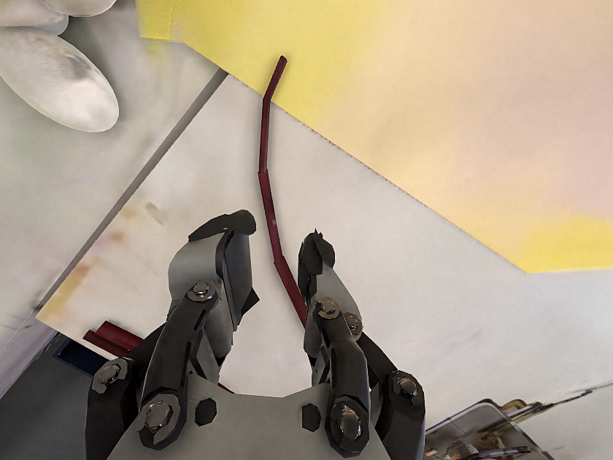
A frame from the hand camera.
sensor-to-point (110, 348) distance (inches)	9
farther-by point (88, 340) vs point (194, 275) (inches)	6
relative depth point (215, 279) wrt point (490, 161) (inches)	-6
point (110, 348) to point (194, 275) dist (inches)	11
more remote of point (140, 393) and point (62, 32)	point (62, 32)
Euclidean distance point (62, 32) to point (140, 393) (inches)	10
